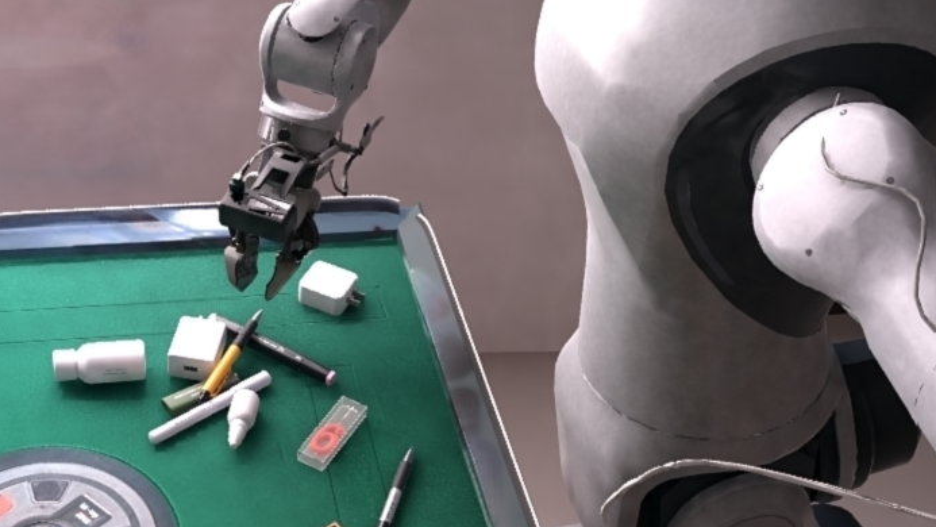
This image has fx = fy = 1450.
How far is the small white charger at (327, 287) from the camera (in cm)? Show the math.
Real size: about 5.8 cm
Edges: (302, 278), (352, 297)
Size in the image = sqrt((352 - 302)^2 + (297 - 278)^2) = 53 px
Distance from the camera = focal length * real size / size in the image = 1450 * 5.8 / 53 = 158.7 cm
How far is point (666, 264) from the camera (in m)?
1.080
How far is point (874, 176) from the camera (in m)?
0.842
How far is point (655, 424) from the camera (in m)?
1.228
